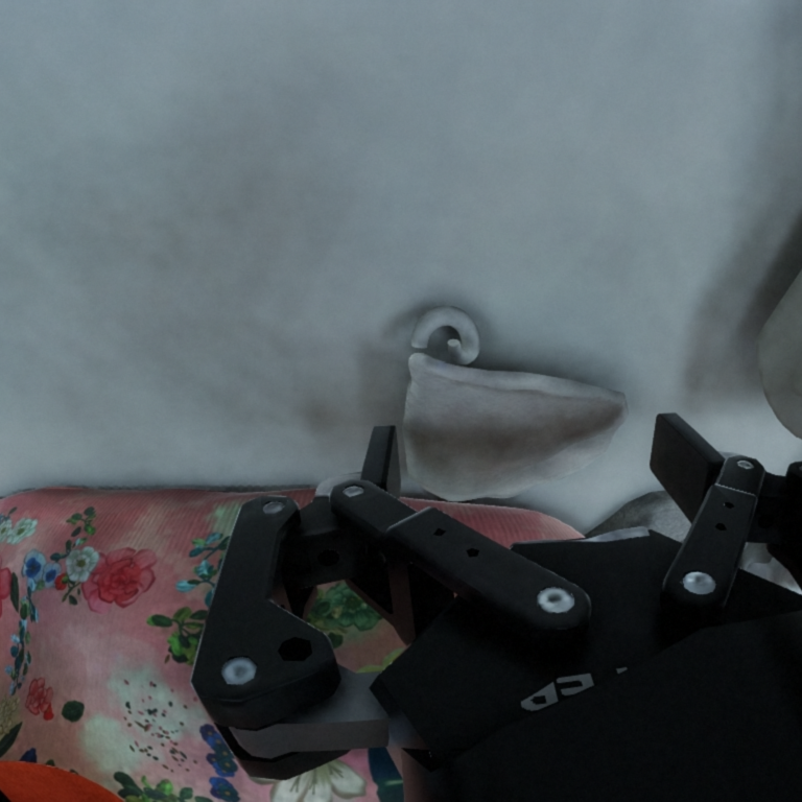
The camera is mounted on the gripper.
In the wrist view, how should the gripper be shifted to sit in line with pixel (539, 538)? Translate 0.5 inches to the right and 2.4 inches down.
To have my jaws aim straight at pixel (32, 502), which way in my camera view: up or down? In the picture, down.
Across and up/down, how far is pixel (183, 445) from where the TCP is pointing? Move 5.5 inches to the left and 0.6 inches down.
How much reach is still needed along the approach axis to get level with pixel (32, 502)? Roughly 0.7 inches.
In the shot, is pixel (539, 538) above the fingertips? No.
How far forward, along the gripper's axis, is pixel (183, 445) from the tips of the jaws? Approximately 0.9 inches.
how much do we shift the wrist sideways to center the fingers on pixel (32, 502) For pixel (32, 502): 9.7 inches to the left.
